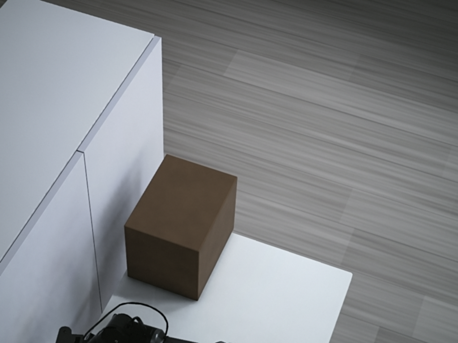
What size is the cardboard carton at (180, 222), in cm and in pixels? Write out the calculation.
Physical size ~ 33.6 cm
Edge pixels: (157, 287), (201, 164)
Apparent size = sqrt((201 - 157)**2 + (287 - 164)**2) = 131 px
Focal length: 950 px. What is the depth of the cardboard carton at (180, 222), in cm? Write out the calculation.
Distance from the camera = focal length * physical size / apparent size = 950 * 33.6 / 131 = 243.7 cm
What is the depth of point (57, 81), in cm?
226.0
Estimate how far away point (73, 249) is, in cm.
225.1
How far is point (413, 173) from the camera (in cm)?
375.8
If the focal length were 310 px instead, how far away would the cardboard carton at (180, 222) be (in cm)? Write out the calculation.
Distance from the camera = focal length * physical size / apparent size = 310 * 33.6 / 131 = 79.5 cm
